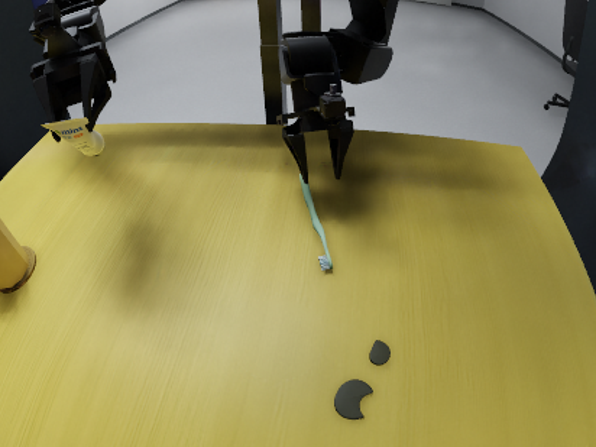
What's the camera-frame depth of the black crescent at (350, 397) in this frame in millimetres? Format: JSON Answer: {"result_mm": 312}
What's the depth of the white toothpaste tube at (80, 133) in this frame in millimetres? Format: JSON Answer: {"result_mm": 294}
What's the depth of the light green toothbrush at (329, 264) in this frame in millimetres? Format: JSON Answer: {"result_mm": 419}
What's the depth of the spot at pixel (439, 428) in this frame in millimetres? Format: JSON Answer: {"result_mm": 283}
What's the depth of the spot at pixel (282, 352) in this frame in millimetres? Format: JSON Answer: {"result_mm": 351}
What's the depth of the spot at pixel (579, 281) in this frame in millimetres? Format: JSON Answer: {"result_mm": 384}
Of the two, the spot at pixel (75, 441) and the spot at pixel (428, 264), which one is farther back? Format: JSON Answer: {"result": "spot at pixel (428, 264)"}
